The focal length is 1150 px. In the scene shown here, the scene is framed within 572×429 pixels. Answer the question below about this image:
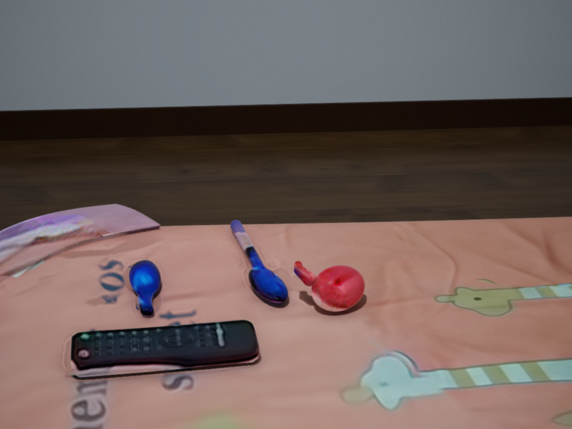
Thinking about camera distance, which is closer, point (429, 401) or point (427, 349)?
point (429, 401)

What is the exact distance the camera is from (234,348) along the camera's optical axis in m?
1.032

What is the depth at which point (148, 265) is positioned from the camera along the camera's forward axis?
1.171 m

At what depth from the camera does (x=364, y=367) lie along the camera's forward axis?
40.58 inches

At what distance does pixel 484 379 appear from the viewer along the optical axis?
100.7 cm

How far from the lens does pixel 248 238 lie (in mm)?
1248

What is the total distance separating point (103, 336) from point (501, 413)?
0.364 meters

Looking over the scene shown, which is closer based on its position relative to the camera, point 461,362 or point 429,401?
point 429,401

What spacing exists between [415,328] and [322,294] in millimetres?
94

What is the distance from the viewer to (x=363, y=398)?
0.978m

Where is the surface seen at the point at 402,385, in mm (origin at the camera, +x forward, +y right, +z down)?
(1000, 101, 148)

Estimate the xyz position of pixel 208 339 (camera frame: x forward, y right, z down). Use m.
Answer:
(1.049, -0.070, 0.114)

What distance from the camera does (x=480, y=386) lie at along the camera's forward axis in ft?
3.265

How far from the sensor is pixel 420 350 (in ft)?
3.469

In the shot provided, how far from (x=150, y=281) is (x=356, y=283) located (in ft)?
0.674

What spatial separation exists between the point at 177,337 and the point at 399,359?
0.665ft
